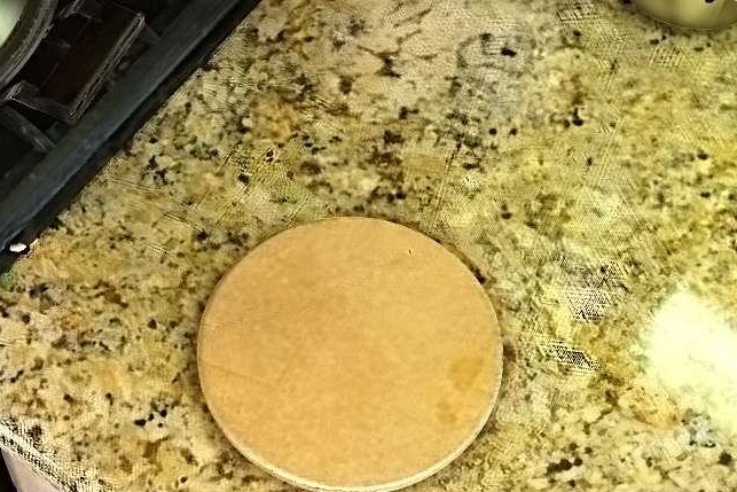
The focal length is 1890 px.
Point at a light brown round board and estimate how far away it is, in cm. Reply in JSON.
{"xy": [374, 384], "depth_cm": 110.7}
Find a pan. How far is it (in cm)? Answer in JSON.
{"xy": [118, 36], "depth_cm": 105.4}
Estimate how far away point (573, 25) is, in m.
1.221
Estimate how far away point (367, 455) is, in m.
1.089
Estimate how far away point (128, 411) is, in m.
1.108
